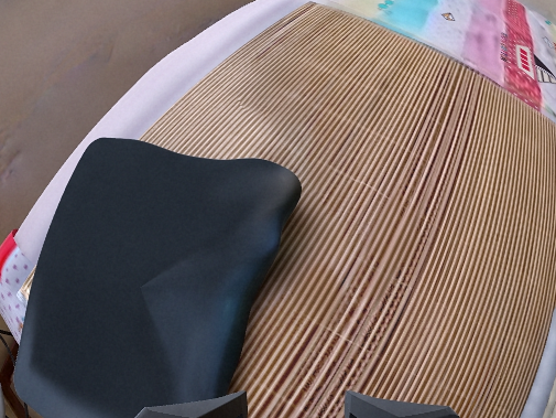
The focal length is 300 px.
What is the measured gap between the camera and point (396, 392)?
23.3 centimetres

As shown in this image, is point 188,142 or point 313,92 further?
point 313,92

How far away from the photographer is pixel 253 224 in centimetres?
26.4

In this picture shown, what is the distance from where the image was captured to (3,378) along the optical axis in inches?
24.47

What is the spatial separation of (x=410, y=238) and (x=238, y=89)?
305 mm

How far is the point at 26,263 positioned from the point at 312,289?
1.207 feet

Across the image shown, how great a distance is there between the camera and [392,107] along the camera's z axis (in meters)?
0.386

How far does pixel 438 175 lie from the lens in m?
0.337

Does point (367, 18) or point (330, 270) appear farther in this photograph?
point (367, 18)

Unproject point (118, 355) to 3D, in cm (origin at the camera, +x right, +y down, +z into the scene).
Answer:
(-13.8, 12.2, 20.7)

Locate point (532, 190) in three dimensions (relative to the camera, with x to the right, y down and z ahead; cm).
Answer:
(36.7, -3.2, 31.9)

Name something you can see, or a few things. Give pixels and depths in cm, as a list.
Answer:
- dark slate-blue folded garment (126, 264): 23.9 cm

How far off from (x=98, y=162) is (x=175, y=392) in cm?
24.3

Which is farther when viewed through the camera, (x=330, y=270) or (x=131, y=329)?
(x=330, y=270)

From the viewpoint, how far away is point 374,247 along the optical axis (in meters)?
0.300

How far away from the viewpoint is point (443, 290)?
0.905ft

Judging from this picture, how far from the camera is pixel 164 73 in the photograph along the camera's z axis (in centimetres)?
41.3

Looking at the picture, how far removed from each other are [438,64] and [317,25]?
9.18 inches
